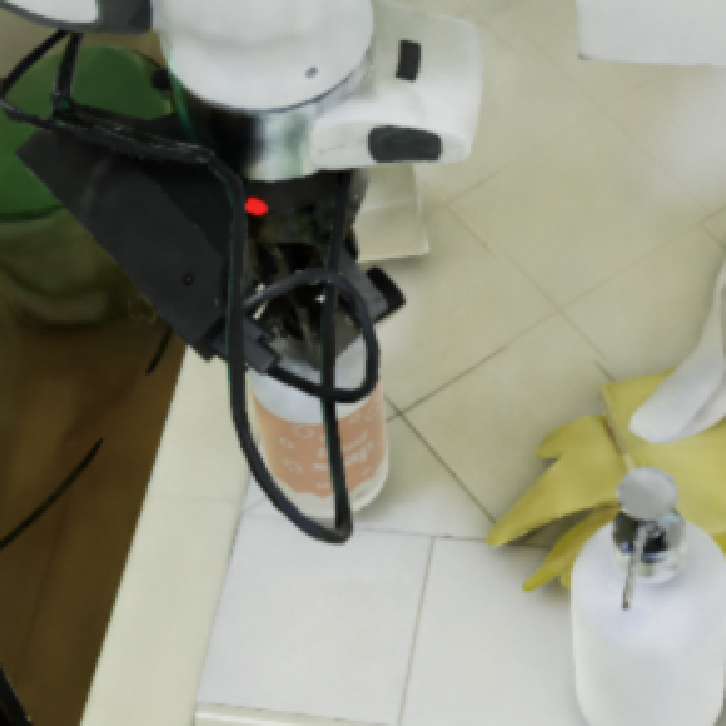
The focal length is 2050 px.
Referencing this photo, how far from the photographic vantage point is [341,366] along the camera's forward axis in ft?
3.360

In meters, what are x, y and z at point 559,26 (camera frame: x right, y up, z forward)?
(0.127, 0.218, 1.327)

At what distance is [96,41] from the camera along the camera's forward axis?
2.517m

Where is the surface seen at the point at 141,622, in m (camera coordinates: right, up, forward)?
(-0.119, -0.139, 1.102)

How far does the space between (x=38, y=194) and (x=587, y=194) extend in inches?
42.39

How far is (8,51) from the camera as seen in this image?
8.406ft

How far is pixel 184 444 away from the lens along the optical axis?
116.3 centimetres

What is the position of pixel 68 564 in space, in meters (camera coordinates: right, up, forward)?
(-0.317, -0.217, 2.204)

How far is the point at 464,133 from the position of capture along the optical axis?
837 millimetres

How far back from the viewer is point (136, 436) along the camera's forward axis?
7.507ft

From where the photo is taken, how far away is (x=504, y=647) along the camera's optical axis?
108.2 cm

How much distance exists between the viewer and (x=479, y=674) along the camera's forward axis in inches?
42.31

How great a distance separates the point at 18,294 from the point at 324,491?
1302mm

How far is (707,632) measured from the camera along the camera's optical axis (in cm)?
94.4

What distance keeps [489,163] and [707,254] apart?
149 millimetres
